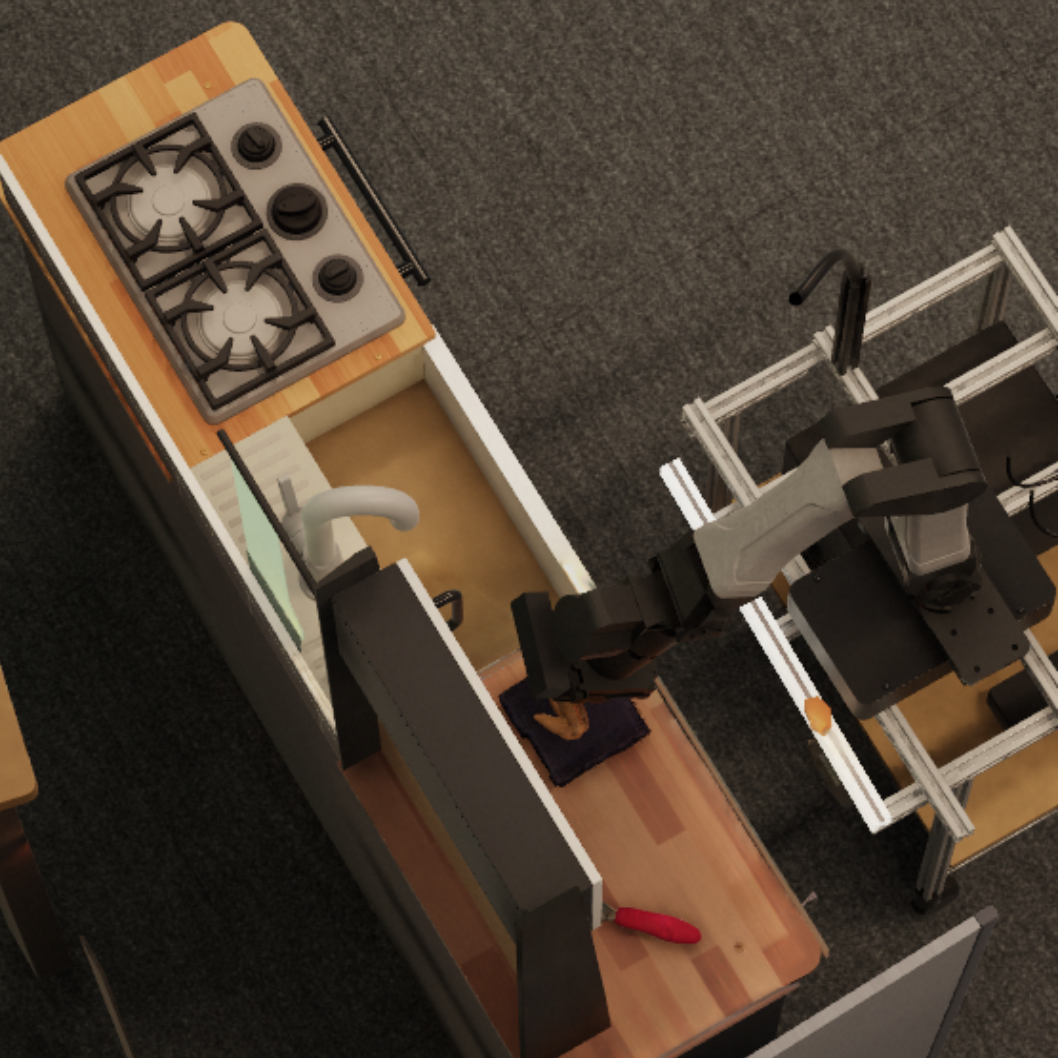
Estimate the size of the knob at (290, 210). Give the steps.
Real size ≈ 4.8 cm
Opposite edges: (271, 210), (321, 210)
Apparent size = 321 - 271 = 50 px
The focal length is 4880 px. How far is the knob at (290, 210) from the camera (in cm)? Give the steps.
Depth = focal length × real size / apparent size = 4880 × 4.8 / 50 = 468.5 cm
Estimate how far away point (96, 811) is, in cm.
500.1
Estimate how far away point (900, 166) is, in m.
5.205
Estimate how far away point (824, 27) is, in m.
5.258
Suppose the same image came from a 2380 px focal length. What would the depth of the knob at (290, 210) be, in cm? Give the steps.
Depth = focal length × real size / apparent size = 2380 × 4.8 / 50 = 228.5 cm
